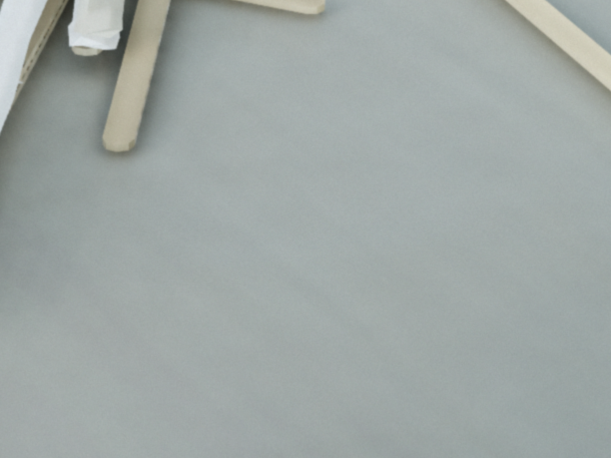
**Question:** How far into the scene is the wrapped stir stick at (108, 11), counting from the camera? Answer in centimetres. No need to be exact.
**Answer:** About 66 centimetres from the camera.

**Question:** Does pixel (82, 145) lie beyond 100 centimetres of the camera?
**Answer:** no

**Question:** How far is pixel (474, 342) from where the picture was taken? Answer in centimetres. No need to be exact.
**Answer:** 58 centimetres or so.

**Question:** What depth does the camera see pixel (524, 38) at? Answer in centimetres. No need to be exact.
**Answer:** Estimated at 68 centimetres.

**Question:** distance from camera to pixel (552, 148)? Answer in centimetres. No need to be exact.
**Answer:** I'd say 64 centimetres.

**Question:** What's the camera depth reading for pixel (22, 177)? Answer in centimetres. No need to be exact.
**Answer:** Close to 63 centimetres.

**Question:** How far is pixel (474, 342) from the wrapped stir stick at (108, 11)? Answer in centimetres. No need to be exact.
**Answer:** The distance is about 12 centimetres.

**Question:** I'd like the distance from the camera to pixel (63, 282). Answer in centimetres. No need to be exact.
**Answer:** It's roughly 59 centimetres from the lens.

